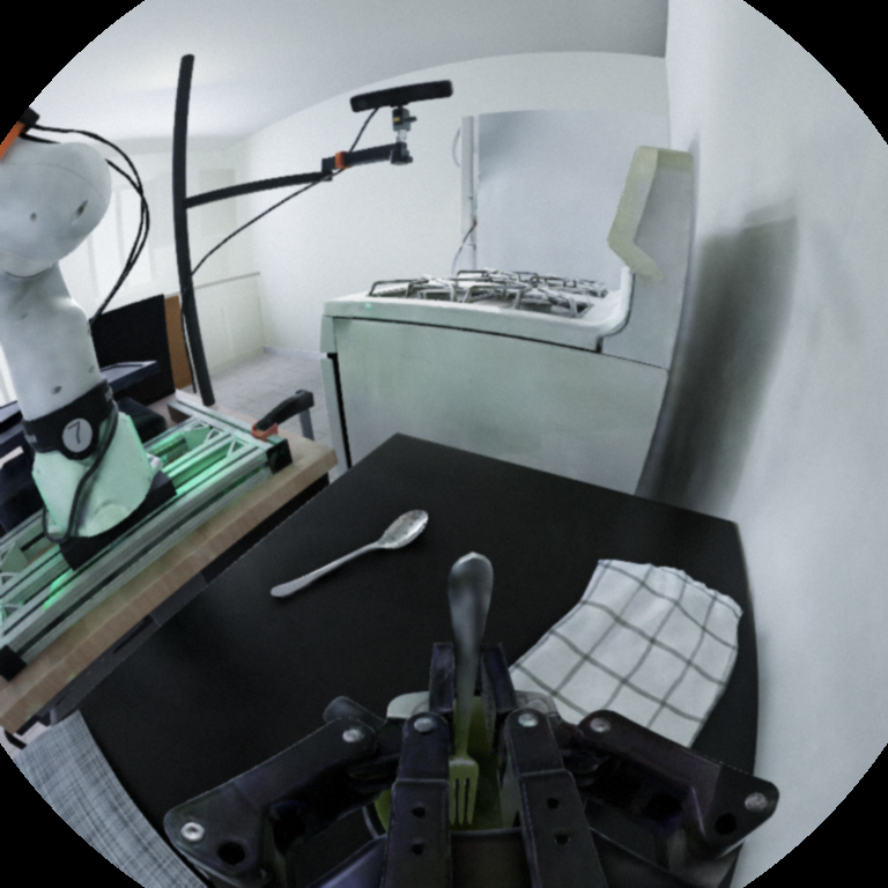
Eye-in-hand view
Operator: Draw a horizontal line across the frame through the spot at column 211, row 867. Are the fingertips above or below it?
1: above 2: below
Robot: 1
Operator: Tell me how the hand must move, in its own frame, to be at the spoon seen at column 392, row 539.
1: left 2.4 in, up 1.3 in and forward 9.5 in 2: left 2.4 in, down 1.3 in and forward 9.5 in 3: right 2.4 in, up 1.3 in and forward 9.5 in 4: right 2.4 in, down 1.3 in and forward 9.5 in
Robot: 2
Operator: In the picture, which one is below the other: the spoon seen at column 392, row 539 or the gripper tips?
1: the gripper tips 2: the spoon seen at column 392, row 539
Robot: 1
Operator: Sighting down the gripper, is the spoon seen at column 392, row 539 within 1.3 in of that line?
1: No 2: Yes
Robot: 1
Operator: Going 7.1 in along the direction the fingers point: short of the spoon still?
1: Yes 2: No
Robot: 1
